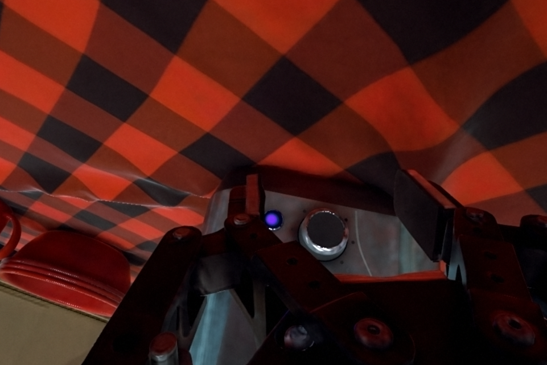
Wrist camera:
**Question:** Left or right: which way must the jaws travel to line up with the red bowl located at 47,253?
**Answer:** Looks like left.

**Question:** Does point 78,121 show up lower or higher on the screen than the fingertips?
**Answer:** Point 78,121 is higher in the photo.

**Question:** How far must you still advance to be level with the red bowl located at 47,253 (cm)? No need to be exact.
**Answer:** Roughly 20 cm ahead of the tips.

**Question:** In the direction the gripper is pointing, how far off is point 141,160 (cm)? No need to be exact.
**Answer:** 10 cm along the approach axis.

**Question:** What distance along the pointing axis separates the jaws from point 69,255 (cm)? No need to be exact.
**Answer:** Around 20 cm forward.

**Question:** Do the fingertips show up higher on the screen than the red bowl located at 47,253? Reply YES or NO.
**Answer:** YES.

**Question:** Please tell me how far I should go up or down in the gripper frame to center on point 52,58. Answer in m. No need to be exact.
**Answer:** The gripper should go 0.05 m up.

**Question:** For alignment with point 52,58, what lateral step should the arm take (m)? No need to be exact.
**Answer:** 0.15 m to the left, approximately.

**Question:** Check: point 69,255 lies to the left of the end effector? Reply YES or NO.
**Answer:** YES.

